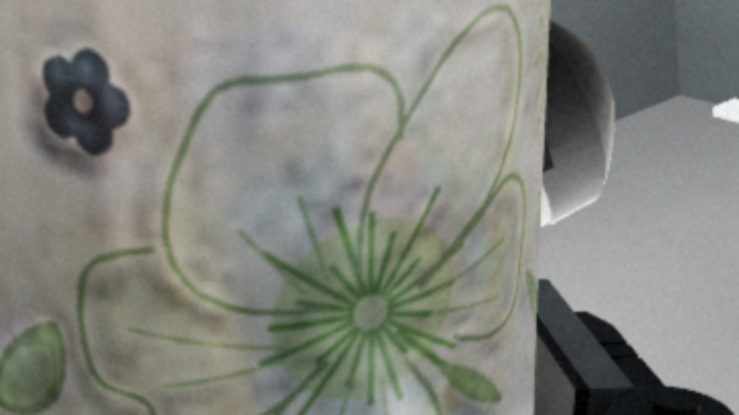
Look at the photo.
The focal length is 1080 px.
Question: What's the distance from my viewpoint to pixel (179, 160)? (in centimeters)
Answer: Around 7.3 cm.

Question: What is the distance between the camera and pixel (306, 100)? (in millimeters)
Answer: Around 73 mm.

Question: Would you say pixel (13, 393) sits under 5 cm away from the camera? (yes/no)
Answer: No.

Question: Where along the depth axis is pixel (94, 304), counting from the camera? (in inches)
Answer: Around 3.1 in.

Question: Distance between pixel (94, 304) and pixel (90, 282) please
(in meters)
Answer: Around 0.002 m.

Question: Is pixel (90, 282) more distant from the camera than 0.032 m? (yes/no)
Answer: Yes.

